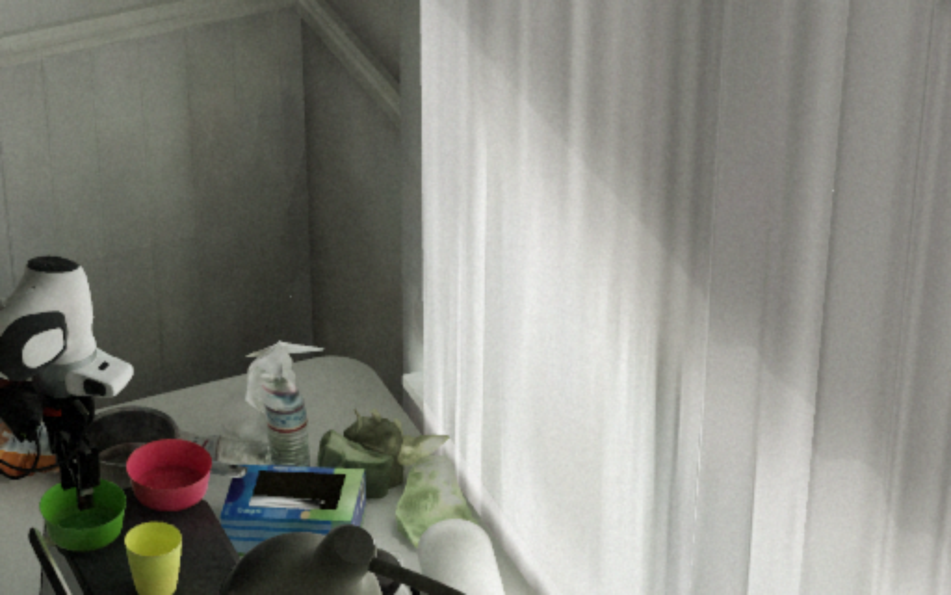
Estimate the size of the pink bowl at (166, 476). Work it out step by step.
Real size ≈ 11.4 cm
Edge pixels: (128, 475), (209, 475)
Apparent size = 209 - 128 = 81 px
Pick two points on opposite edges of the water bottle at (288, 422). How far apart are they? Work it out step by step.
Real size ≈ 6.2 cm
Edge pixels: (267, 426), (308, 419)
Apparent size = √((308 - 267)² + (426 - 419)²) = 42 px
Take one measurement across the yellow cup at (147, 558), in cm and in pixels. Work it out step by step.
Real size ≈ 6.8 cm
Edge pixels: (128, 558), (180, 558)
Apparent size = 180 - 128 = 52 px
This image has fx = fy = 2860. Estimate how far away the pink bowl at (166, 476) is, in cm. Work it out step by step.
Depth = focal length × real size / apparent size = 2860 × 11.4 / 81 = 402.5 cm
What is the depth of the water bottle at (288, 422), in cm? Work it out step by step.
Depth = focal length × real size / apparent size = 2860 × 6.2 / 42 = 422.2 cm
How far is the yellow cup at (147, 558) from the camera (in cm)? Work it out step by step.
Depth = focal length × real size / apparent size = 2860 × 6.8 / 52 = 374.0 cm
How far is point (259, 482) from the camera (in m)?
4.30
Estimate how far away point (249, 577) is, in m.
3.25
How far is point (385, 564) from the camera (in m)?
3.17
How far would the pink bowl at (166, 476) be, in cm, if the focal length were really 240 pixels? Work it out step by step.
Depth = focal length × real size / apparent size = 240 × 11.4 / 81 = 33.8 cm
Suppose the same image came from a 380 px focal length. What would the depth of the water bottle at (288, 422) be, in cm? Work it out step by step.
Depth = focal length × real size / apparent size = 380 × 6.2 / 42 = 56.1 cm
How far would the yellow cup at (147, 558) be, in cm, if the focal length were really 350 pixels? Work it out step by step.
Depth = focal length × real size / apparent size = 350 × 6.8 / 52 = 45.8 cm
